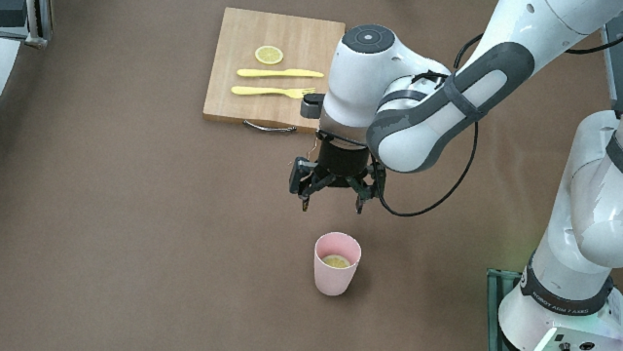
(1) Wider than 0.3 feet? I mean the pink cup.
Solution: no
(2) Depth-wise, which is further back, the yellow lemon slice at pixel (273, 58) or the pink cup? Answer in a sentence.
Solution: Between the yellow lemon slice at pixel (273, 58) and the pink cup, the object deeper in the scene is the yellow lemon slice.
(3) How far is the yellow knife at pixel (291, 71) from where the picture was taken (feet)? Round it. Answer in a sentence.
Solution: The camera is separated from the yellow knife at pixel (291, 71) by 6 feet.
